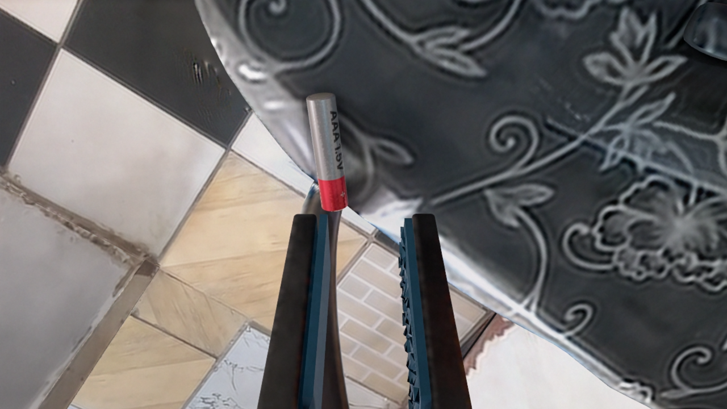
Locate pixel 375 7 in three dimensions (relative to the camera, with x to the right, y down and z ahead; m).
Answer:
(0.004, -0.066, 0.175)

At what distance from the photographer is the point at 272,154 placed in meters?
0.99

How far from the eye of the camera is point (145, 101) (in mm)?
944

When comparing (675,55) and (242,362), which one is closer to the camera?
(675,55)

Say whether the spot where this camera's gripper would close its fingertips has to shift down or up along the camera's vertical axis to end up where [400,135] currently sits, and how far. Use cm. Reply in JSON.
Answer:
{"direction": "up", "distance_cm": 3.6}

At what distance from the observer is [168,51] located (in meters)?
0.91

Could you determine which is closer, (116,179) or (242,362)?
(116,179)

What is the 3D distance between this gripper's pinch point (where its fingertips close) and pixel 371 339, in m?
1.07

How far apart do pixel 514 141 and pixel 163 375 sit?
1.21 meters

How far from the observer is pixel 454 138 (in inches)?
7.65

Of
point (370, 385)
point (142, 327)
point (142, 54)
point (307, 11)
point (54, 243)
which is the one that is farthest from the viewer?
point (370, 385)

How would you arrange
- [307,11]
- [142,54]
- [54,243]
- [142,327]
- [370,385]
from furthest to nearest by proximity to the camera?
[370,385] > [142,327] > [54,243] > [142,54] > [307,11]

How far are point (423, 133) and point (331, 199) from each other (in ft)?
0.14

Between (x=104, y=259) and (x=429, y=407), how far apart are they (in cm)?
105.5

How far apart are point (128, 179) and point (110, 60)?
22.4cm

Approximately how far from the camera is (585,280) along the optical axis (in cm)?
22.2

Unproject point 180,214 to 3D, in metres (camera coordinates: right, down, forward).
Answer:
(-0.365, 0.020, 1.036)

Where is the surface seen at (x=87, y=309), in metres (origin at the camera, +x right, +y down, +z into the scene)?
(-0.478, 0.182, 0.899)

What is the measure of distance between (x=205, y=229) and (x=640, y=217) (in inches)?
37.31

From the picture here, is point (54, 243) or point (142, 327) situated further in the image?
point (142, 327)

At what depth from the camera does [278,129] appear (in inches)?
7.58

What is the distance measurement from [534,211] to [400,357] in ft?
3.44

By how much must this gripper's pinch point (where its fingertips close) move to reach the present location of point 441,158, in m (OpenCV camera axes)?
(0.030, -0.028, 0.054)

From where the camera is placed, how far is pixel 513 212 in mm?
208

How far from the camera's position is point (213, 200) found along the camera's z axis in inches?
40.39

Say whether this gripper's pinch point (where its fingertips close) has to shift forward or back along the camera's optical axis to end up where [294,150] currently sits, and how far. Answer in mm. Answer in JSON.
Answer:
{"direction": "forward", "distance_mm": 52}

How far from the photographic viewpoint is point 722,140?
19.6cm
